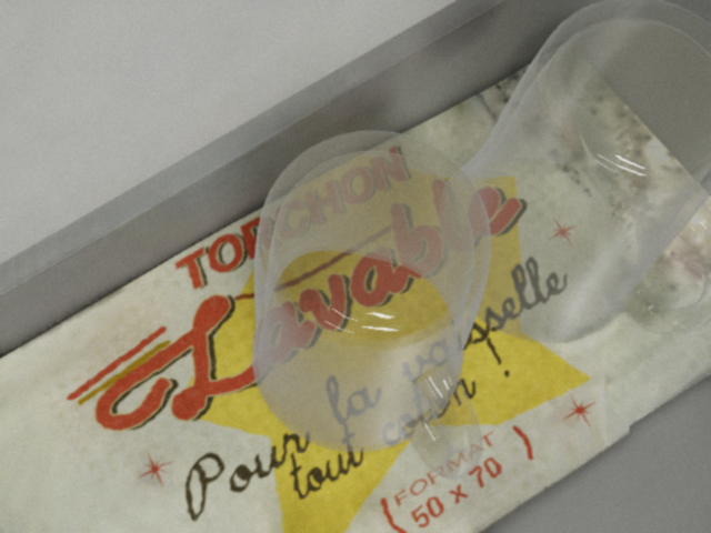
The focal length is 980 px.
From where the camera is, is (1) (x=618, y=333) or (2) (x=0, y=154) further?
(1) (x=618, y=333)

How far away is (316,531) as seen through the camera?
1.923 ft

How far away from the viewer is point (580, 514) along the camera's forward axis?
590 mm

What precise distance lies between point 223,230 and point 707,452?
33.2 centimetres

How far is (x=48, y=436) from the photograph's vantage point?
611 millimetres

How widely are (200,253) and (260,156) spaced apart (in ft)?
0.265

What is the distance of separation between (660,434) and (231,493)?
26.7 centimetres

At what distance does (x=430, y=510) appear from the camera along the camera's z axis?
0.590 meters

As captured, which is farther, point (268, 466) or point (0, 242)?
point (268, 466)

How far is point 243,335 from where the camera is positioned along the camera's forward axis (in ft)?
2.089

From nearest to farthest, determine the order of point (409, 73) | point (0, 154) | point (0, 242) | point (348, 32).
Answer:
point (0, 154) < point (0, 242) < point (348, 32) < point (409, 73)

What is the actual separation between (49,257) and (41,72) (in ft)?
0.446

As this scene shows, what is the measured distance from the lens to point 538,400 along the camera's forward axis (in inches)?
24.20

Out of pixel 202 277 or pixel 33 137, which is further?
pixel 202 277

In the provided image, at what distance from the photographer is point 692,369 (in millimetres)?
621

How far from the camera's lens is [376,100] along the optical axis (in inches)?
24.59

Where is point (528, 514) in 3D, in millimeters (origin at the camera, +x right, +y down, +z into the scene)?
(104, 149, 591)

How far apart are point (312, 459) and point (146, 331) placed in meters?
0.135

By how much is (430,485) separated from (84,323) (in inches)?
9.25

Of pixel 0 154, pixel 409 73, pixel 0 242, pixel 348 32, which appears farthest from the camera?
pixel 409 73

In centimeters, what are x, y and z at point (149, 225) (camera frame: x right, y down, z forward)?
(-12.2, -2.4, 58.2)

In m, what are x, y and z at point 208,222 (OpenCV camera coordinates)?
(-0.093, -0.028, 0.621)

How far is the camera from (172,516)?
0.591 metres
